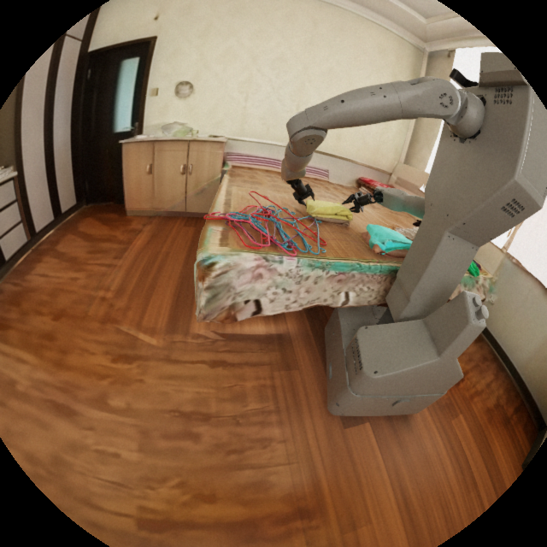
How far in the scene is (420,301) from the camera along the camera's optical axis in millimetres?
643

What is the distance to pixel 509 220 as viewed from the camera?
0.334 meters

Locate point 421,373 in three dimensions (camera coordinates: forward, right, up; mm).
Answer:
(513, 451, -303)

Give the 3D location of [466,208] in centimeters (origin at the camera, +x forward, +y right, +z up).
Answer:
(41.0, 51.6, 17.3)

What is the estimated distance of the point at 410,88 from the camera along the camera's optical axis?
333 millimetres

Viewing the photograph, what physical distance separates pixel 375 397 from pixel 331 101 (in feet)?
2.968

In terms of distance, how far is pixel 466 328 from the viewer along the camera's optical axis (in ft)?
1.321

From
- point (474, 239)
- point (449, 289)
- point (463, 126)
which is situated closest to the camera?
point (463, 126)

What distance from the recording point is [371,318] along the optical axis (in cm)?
92.6

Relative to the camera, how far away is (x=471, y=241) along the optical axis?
487mm

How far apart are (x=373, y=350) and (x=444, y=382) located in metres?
0.335

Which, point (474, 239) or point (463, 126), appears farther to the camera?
point (474, 239)

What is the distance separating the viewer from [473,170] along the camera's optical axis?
0.366 metres

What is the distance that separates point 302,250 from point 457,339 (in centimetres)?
58.1

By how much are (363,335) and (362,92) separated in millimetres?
733

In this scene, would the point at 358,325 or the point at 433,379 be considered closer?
the point at 433,379

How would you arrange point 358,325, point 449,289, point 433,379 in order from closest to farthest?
point 433,379
point 449,289
point 358,325

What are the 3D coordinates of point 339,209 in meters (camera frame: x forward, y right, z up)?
(1.050, 0.337, 0.324)

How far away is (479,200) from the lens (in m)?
0.355

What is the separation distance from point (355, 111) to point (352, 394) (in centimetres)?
83.1

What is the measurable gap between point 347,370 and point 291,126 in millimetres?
804

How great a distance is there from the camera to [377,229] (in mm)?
973

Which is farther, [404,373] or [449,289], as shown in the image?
[449,289]
